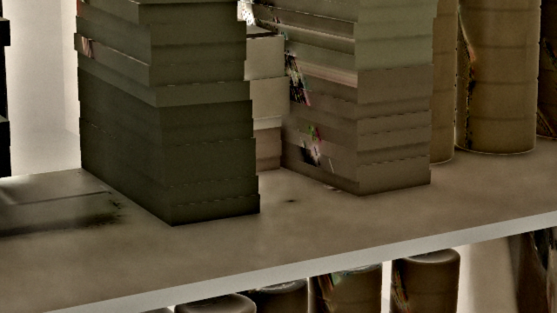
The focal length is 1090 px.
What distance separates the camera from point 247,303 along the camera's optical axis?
4.719 feet

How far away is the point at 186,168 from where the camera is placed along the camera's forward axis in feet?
3.715

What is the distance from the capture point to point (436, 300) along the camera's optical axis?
1.602m

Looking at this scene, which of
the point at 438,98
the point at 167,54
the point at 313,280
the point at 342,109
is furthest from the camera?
the point at 313,280

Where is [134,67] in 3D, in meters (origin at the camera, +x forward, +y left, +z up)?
(1.139, 0.151, 0.094)

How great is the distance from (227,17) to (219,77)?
6.3cm

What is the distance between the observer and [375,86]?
48.10 inches

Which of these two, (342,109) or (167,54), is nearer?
(167,54)

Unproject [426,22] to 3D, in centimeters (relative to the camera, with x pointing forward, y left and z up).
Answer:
(123.6, -16.8, 15.3)

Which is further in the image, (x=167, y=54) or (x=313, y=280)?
(x=313, y=280)

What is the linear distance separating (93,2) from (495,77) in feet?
1.751

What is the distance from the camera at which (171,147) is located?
1.121 meters

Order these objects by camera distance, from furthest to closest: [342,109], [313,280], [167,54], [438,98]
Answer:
[313,280]
[438,98]
[342,109]
[167,54]

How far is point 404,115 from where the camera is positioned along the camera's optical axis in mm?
1253

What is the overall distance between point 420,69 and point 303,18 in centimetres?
15.0

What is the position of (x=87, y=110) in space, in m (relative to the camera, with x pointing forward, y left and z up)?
(1.332, 0.234, 0.056)

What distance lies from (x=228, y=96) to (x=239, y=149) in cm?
5.9

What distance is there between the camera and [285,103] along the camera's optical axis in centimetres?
132.3

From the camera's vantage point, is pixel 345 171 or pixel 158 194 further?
pixel 345 171

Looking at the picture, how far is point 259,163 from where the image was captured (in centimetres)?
134.9

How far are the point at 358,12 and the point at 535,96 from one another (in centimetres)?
38.4

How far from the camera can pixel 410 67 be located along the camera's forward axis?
48.83 inches

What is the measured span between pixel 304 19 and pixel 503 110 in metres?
0.328
